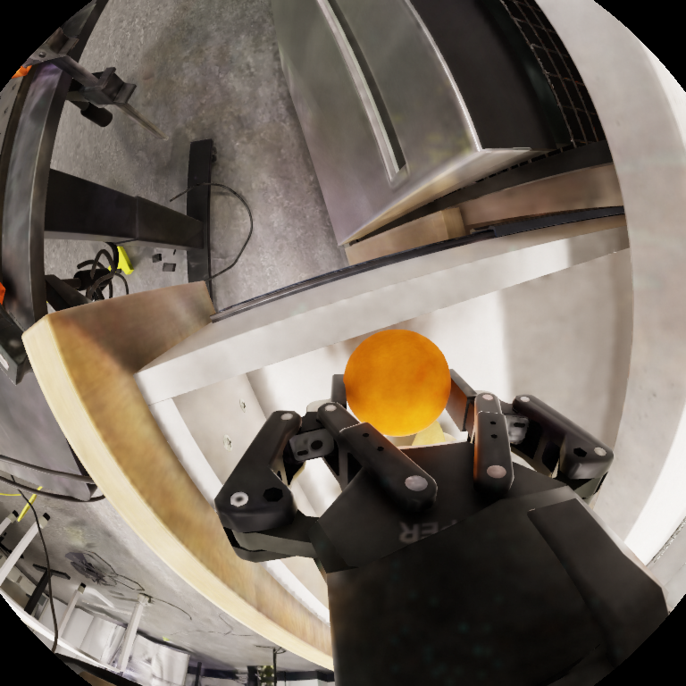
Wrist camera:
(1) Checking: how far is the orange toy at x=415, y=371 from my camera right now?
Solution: 13.1 centimeters, roughly.
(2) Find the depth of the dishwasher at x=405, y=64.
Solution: I'd estimate 9.0 centimeters.
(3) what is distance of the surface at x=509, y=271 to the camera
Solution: It's roughly 9.6 centimeters from the lens.
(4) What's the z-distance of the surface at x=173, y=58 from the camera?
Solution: Looks like 57.4 centimeters.
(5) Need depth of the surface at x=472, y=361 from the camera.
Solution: 21.0 centimeters.
